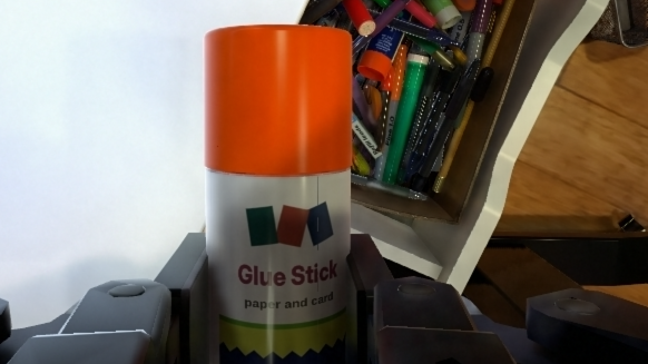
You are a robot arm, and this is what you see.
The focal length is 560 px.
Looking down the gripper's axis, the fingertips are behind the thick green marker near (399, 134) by 15 inches.
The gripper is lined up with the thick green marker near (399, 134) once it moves 4 inches right and 0 inches up.
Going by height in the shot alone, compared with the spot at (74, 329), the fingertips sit higher.
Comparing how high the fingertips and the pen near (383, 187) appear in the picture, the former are lower.
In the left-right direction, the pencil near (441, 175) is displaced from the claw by 5 inches right.
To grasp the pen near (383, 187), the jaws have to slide right.
